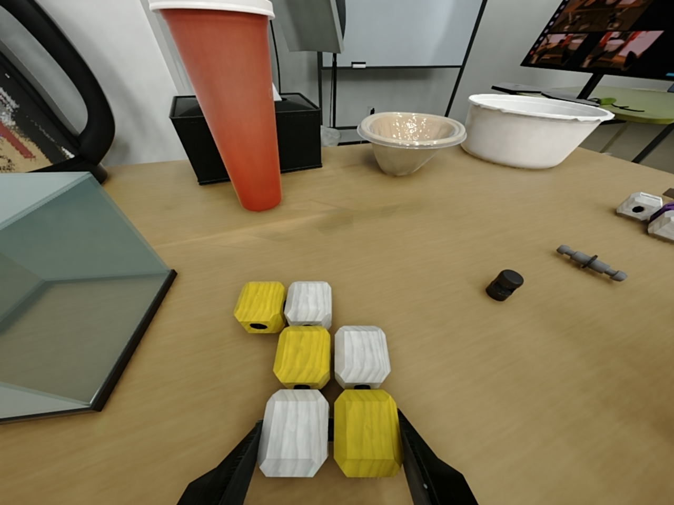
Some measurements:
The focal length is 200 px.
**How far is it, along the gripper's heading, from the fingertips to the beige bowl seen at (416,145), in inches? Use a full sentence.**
The approach-axis offset between the TCP and the beige bowl seen at (416,145) is 7.6 in.

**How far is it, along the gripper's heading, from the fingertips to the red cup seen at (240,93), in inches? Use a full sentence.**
The approach-axis offset between the TCP and the red cup seen at (240,93) is 3.5 in.

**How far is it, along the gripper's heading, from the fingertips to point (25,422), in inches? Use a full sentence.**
The approach-axis offset between the TCP and point (25,422) is 0.4 in.

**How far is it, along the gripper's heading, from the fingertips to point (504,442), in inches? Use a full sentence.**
The approach-axis offset between the TCP and point (504,442) is 0.3 in.

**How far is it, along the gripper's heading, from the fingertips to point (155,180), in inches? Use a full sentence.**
The approach-axis offset between the TCP and point (155,180) is 9.1 in.

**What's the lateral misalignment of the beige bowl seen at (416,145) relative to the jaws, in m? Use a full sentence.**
To line the gripper up with the beige bowl seen at (416,145), it needs to move 0.113 m to the right.

